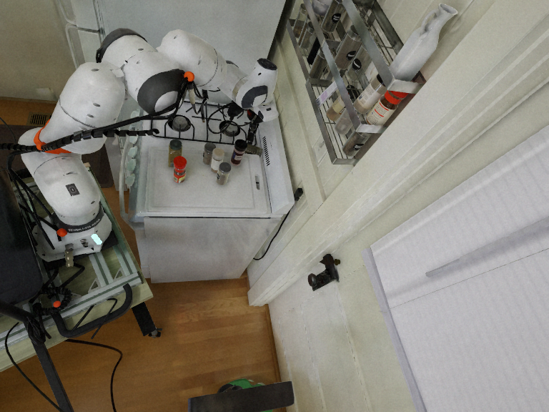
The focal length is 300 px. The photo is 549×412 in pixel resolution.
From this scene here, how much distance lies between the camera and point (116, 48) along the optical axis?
64.4 cm

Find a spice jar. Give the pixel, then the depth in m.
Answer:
(368, 101), 0.708 m

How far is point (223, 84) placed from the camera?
100.0 cm

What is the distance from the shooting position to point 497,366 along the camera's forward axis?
1.947 ft

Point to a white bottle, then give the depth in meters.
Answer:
[428, 43], 0.556 meters

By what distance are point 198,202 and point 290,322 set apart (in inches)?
36.10

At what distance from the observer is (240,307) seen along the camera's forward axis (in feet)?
6.341

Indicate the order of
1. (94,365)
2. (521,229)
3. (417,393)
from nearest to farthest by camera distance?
(521,229), (417,393), (94,365)

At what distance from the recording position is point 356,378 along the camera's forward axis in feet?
3.521

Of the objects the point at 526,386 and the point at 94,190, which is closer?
the point at 526,386

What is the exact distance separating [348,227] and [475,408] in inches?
20.64

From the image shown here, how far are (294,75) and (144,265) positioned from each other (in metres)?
1.187

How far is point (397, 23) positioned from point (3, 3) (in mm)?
2137

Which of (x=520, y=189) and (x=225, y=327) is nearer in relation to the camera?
(x=520, y=189)

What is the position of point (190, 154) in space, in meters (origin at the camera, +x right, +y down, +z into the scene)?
(-0.340, -0.207, 1.230)

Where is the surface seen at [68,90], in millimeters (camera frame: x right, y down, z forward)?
(-408, -229, 604)

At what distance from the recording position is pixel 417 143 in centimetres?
62.7

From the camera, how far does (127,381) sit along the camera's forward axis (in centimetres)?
158.9

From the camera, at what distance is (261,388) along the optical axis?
0.508m
